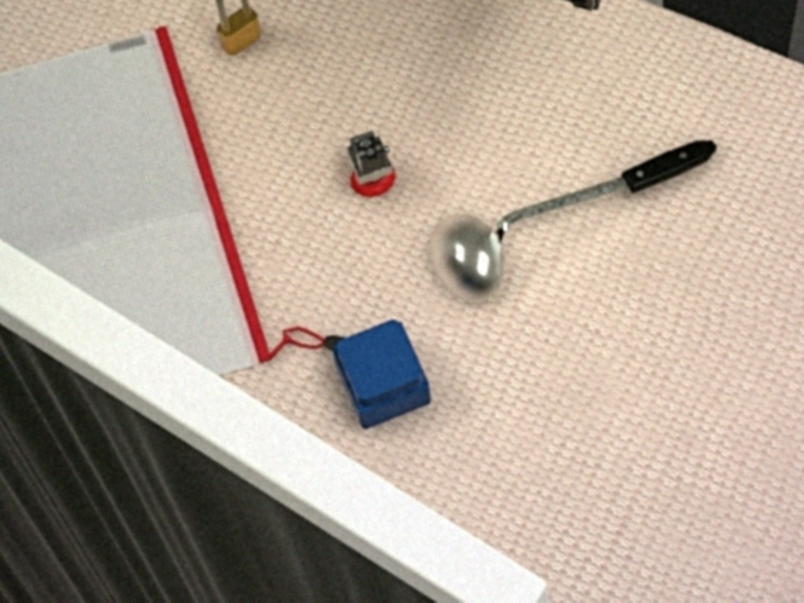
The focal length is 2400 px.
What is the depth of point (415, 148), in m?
1.98
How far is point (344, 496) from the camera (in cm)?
88.4
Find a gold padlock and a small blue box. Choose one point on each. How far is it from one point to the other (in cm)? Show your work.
Gold padlock: pixel (235, 33), depth ≈ 200.1 cm
Small blue box: pixel (394, 378), depth ≈ 183.6 cm
Offset in the image plane ≈ 30.7 cm
Depth offset = 200.1 - 183.6 = 16.5 cm
Distance = √(offset in the image plane² + depth offset²) = √(30.7² + 16.5²) = 34.9 cm
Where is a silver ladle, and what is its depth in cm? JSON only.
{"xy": [458, 235], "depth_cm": 191.1}
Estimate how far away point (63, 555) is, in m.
1.38
